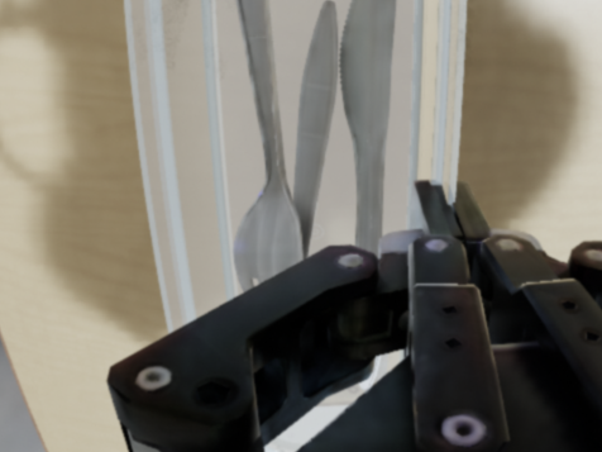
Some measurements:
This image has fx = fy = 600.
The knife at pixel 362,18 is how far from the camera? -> 16.9 cm
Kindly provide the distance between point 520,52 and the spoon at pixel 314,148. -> 12.1 cm
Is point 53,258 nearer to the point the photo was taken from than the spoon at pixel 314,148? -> No
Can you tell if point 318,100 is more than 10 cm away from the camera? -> Yes
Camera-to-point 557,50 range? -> 24.2 cm
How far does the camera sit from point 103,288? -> 34.2 cm
